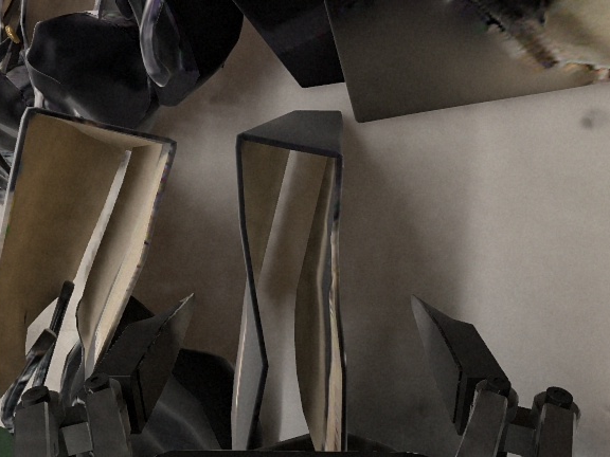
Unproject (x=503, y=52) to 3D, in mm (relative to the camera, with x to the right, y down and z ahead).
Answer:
(129, -115, 273)

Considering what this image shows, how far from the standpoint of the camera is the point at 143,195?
0.914 feet

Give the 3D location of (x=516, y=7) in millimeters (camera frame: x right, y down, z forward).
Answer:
(124, -130, 246)

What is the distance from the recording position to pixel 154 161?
277 millimetres

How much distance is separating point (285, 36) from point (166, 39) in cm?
9.1

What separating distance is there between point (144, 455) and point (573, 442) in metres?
0.32

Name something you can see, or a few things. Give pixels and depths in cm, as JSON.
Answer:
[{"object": "long narrow open container", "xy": [321, 375], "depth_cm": 20.0}]

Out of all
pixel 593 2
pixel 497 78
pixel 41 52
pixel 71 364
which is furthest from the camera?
pixel 71 364

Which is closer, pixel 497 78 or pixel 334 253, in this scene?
pixel 334 253

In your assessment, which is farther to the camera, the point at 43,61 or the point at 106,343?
the point at 43,61

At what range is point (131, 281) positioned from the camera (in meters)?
0.24

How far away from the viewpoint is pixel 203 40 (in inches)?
12.93

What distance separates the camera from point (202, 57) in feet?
1.09

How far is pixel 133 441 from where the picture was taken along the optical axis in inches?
12.58

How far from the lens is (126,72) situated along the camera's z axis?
373 mm

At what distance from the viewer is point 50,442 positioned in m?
0.08

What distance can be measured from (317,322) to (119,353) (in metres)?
0.11

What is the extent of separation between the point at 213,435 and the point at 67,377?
0.720ft
